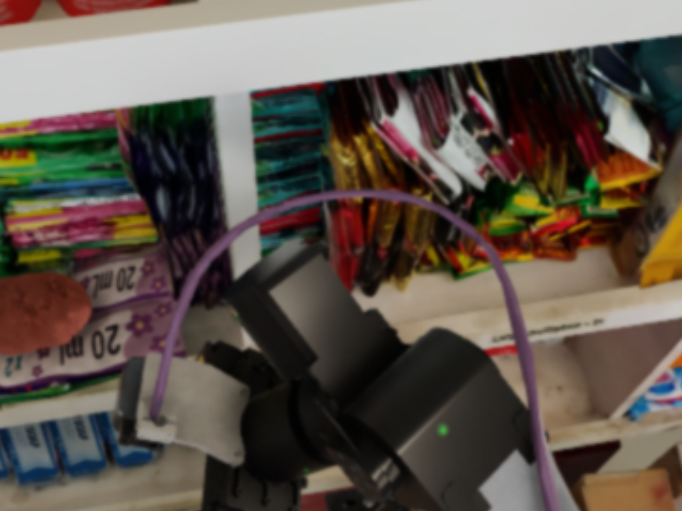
**Question:** What's the distance from my viewpoint to point (553, 393)? Give it in mm.
**Answer:** It's roughly 1441mm from the lens.

**Question:** From the camera, how far is point (64, 453)? Give it in mm.
**Answer:** Estimated at 1307mm.

**Question:** What's the 3D distance the sachet located at (126, 277) to point (480, 126)? Give it in mm.
**Answer:** Close to 387mm.

**Question:** distance from camera to the sachet located at (126, 277)? Give it in mm.
**Answer:** It's roughly 913mm from the lens.

**Question:** For my depth test, please say which of point (344, 181) and point (500, 320) is the farther object.
**Answer:** Point (500, 320), by depth.

**Question:** Give me the depth of point (480, 126). Give it in mm.
**Answer:** Close to 783mm.

**Question:** the depth at point (558, 151)? Give it in mm.
**Answer:** The camera is 799mm from point (558, 151).

**Question:** please estimate depth for point (466, 329)
Give it in mm.
**Answer:** It's roughly 918mm from the lens.

